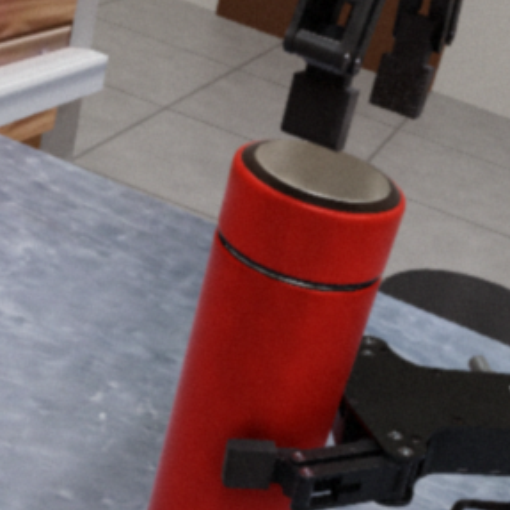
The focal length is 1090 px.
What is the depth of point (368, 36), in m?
0.30
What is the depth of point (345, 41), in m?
0.29
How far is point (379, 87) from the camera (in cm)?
38.2
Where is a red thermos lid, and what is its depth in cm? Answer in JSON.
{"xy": [334, 201], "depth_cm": 37.5}
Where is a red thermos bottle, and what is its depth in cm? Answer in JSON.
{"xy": [253, 379], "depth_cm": 40.5}
